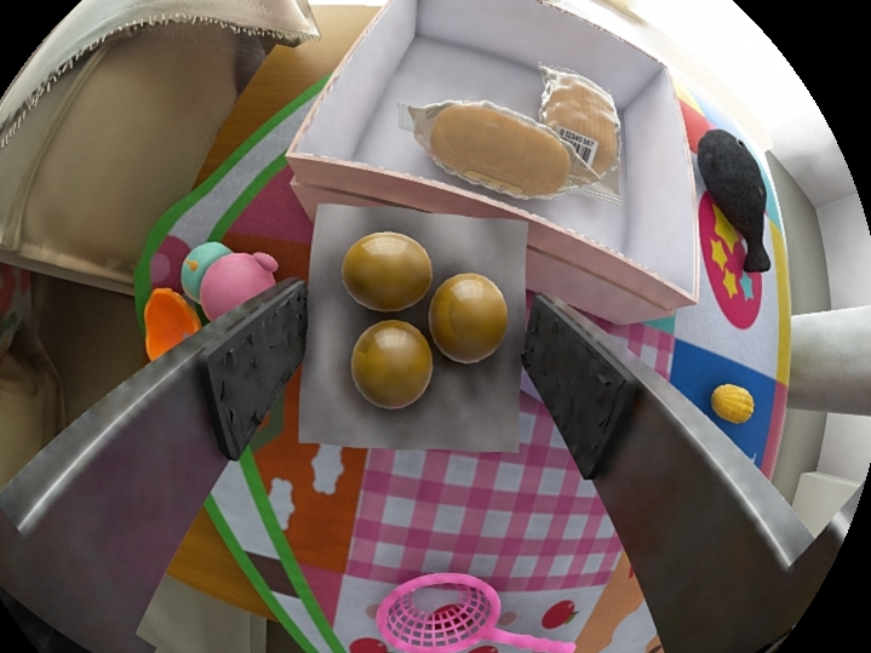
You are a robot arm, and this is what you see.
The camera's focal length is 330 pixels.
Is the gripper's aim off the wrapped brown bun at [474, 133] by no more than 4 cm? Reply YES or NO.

NO

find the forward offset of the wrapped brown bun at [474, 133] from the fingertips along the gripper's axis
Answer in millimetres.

approximately 66 mm

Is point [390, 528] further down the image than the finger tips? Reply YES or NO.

YES

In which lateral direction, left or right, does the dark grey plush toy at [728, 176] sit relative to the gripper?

right

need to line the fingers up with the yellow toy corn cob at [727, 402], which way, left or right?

right

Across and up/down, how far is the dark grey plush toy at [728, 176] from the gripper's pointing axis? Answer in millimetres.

255 mm to the right / 99 mm up

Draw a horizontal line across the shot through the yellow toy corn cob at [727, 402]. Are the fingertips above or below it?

above

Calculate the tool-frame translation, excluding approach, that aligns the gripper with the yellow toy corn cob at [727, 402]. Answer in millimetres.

227 mm to the right / 67 mm down

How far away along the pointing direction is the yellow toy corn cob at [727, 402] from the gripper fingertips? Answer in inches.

approximately 1.7 in

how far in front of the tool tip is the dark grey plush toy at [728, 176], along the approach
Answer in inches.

approximately 4.4 in

